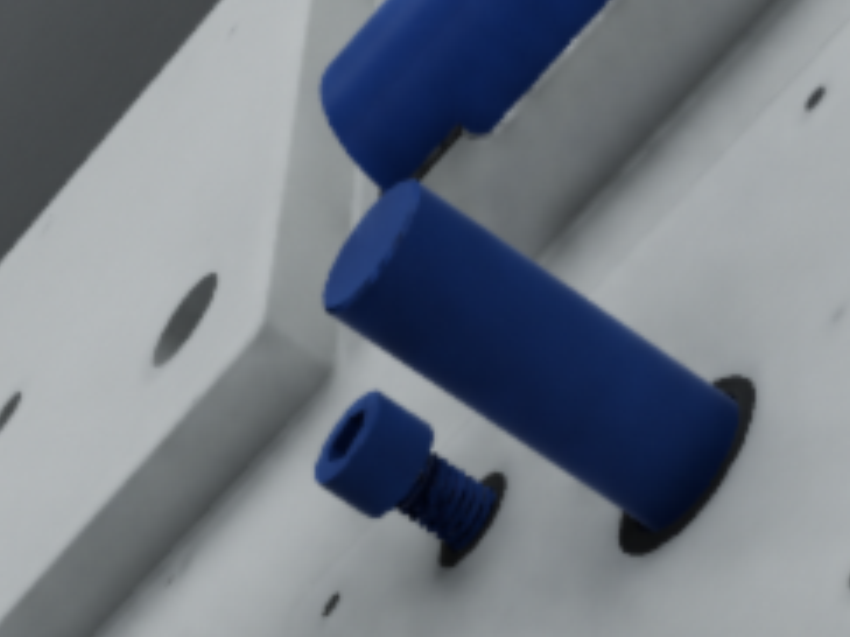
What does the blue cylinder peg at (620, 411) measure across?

1.6 centimetres

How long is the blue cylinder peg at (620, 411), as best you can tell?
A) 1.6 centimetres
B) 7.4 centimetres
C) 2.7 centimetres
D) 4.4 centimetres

D

